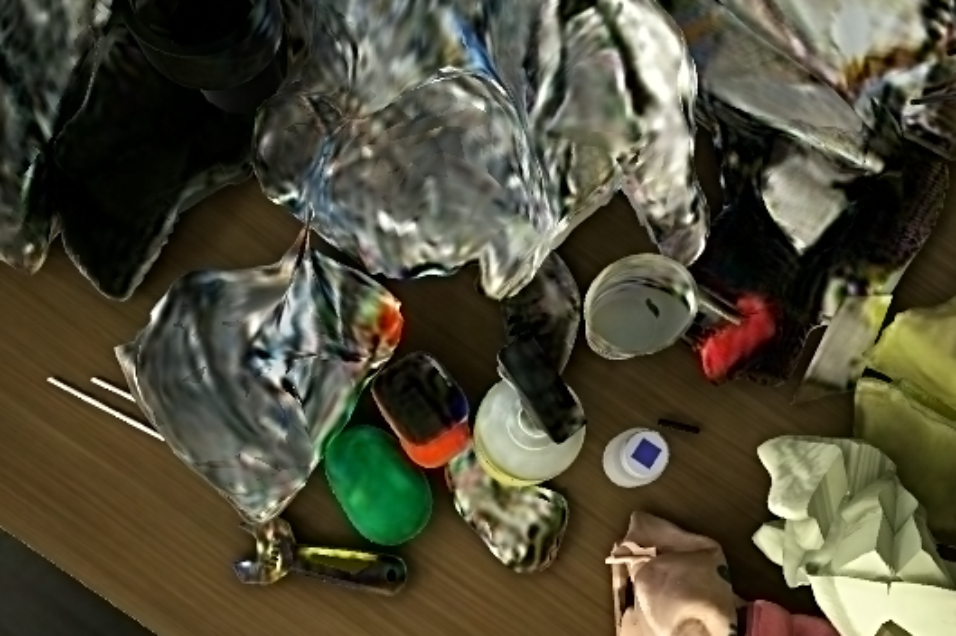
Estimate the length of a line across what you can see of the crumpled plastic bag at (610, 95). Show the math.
True span: about 11.4 cm
Edge pixels: (526, 103), (697, 88)
Span in the image = sqrt((697 - 526)^2 + (103 - 88)^2) = 172 px
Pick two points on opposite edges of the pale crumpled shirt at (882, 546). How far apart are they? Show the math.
True span: about 9.1 cm
Edge pixels: (816, 601), (926, 511)
Span in the image = sqrt((926 - 816)^2 + (601 - 511)^2) = 142 px
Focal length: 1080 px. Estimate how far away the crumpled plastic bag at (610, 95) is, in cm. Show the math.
Depth = focal length * true span / span in the image = 1080 * 11.4 / 172 = 71.6 cm
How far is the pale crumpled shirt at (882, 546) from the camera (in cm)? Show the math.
Depth = focal length * true span / span in the image = 1080 * 9.1 / 142 = 69.2 cm
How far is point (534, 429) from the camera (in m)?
0.602
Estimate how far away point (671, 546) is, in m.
0.745
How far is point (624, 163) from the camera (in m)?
0.766
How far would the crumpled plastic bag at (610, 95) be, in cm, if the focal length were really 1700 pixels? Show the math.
Depth = focal length * true span / span in the image = 1700 * 11.4 / 172 = 112.7 cm
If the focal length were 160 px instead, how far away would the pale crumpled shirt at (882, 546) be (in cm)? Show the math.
Depth = focal length * true span / span in the image = 160 * 9.1 / 142 = 10.3 cm
